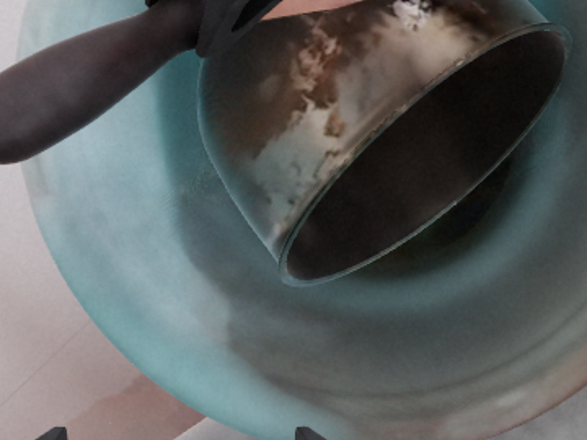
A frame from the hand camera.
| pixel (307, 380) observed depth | 0.315 m |
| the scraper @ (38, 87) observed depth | 0.168 m |
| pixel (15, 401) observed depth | 0.652 m |
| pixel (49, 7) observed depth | 0.274 m |
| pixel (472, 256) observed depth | 0.510 m |
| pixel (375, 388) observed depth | 0.308 m |
